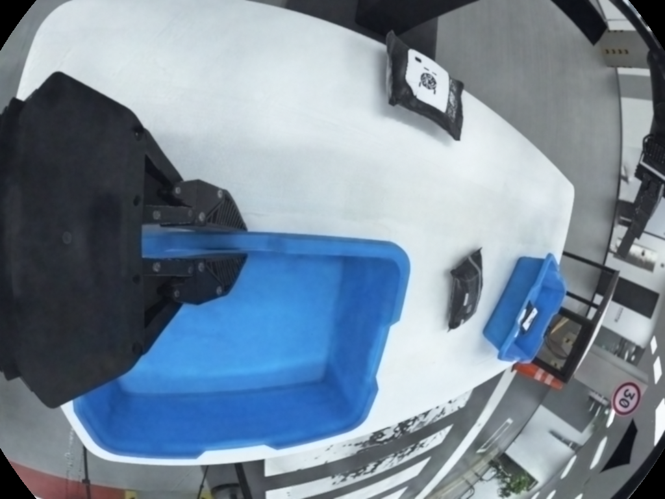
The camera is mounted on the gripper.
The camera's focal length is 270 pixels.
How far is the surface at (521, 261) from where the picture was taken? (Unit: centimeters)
46 centimetres
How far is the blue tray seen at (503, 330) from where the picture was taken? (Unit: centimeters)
44 centimetres
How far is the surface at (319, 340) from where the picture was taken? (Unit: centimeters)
31 centimetres
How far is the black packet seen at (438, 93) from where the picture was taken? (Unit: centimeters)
24 centimetres
